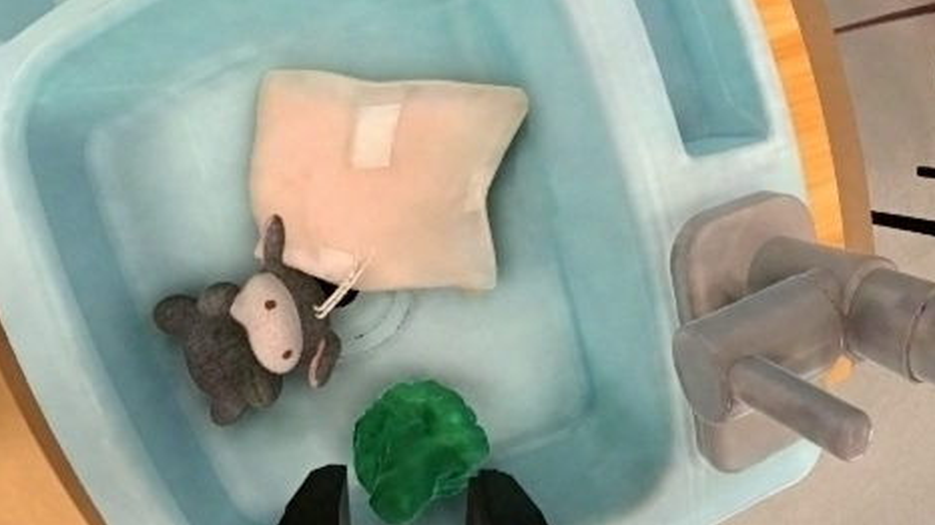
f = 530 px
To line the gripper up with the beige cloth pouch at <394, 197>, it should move 1cm to the left and 10cm up.
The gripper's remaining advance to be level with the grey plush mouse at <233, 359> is 3cm.
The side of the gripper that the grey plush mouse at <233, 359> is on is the left.
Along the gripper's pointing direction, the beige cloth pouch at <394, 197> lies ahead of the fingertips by 3cm.
